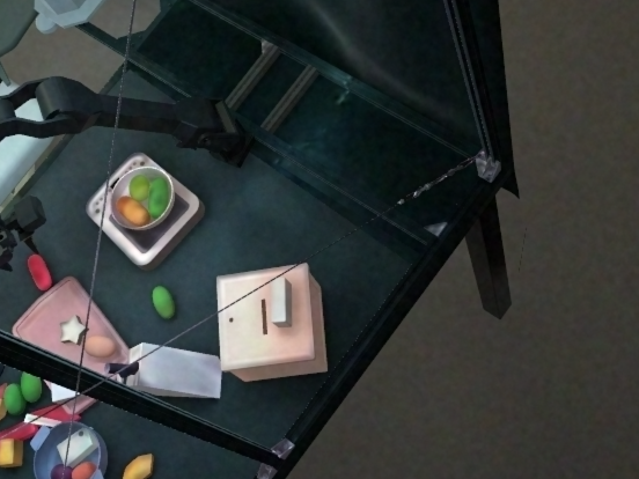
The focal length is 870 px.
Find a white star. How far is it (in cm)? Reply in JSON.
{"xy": [68, 332], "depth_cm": 154.0}
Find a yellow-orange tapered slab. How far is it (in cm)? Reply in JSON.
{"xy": [139, 470], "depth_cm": 142.2}
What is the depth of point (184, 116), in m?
1.440
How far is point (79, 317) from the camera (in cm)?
155.7
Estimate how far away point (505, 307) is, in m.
2.076
